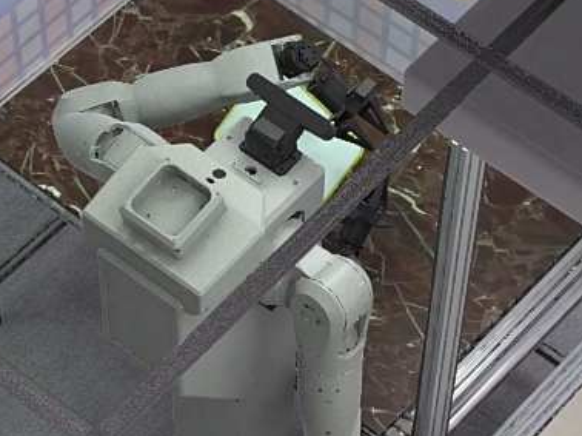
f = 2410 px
**Question:** Estimate depth: pixel (x=160, y=218). Report lengths in m. Just the number.
**Answer:** 3.96

**Question:** Checking: how far is pixel (x=191, y=171) from my camera right now in m? Just the number.
**Answer:** 3.95

**Question:** Tell me how far into the scene pixel (x=325, y=150) sits, measured from the camera. Report lengths in m. Just the number.
**Answer:** 4.86

